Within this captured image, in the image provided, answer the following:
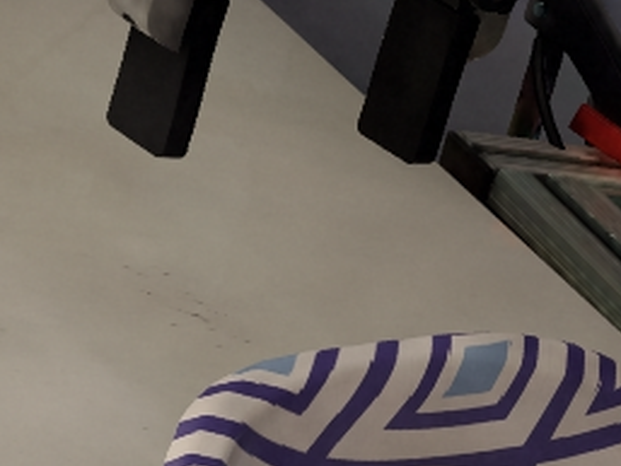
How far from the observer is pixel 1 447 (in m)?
0.79

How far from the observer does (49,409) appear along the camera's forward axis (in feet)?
2.69

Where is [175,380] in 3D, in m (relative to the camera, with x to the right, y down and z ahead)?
(-0.034, 0.037, 0.857)

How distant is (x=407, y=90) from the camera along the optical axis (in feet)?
2.55

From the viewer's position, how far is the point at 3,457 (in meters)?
0.79

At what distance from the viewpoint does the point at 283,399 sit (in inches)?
30.14

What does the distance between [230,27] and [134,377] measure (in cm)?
31.3

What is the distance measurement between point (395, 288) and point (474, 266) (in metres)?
0.04

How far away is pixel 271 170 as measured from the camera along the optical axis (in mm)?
1024

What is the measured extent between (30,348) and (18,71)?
0.21 meters

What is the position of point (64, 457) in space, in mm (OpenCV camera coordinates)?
(-57, 52, 797)

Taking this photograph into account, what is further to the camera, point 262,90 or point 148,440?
point 262,90

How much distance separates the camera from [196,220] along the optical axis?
96.6 centimetres

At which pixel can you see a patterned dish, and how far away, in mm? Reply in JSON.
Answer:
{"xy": [404, 426], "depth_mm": 787}

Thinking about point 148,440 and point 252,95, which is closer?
point 148,440

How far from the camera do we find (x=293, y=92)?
3.607 feet

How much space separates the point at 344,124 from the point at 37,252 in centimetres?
19.7
